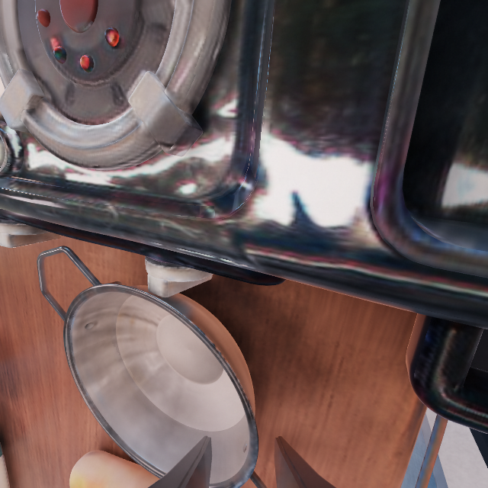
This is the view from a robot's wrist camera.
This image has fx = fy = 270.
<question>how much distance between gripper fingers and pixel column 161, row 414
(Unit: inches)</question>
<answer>My estimate: 2.4 in.</answer>
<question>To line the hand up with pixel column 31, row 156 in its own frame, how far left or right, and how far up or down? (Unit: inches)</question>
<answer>You'd move 2.9 in left and 4.1 in up.</answer>
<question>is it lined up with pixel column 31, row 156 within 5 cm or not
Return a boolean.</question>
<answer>False</answer>
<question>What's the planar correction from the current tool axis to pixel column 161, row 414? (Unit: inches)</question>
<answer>Move 1.7 in left and 1.0 in down.</answer>
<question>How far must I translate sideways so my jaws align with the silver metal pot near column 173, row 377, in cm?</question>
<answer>3.8 cm left or so.</answer>
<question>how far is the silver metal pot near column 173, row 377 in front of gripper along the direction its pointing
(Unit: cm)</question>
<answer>4.1 cm ahead.</answer>
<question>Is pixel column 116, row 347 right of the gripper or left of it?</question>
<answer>Pixel column 116, row 347? left.</answer>
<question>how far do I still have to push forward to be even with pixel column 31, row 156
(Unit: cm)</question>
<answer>2.8 cm forward.</answer>
